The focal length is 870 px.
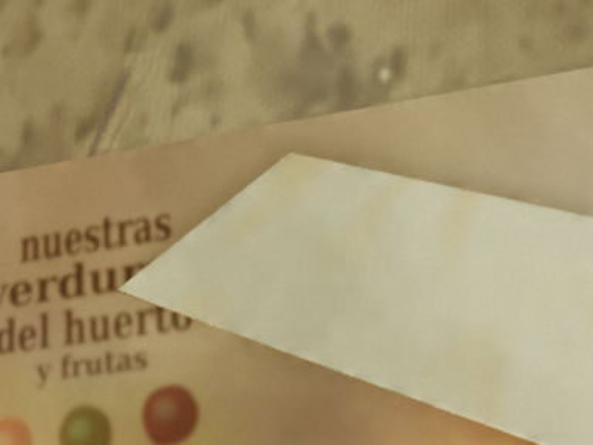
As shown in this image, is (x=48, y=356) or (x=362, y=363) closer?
(x=362, y=363)

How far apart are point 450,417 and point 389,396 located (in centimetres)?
1.5

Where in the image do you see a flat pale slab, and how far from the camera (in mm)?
[468,308], 211 mm

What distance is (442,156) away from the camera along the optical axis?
0.736 feet

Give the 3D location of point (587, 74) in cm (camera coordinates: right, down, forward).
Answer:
(7.4, -3.7, 21.9)

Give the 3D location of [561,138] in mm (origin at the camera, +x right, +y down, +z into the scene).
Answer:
(66, -21, 216)

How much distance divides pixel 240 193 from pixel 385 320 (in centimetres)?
5.3

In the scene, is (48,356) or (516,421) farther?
(48,356)

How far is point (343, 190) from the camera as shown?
22.8 centimetres

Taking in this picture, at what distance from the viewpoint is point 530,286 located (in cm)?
20.8

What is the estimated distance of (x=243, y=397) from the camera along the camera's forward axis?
0.737 ft

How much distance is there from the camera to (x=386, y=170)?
22.8cm

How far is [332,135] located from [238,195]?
0.030 m

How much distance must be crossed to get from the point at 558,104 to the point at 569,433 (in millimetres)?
81

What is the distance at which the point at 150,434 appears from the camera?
0.230 meters

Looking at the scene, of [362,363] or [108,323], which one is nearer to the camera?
[362,363]

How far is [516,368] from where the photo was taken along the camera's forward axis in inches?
8.03

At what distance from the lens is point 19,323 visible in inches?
9.82
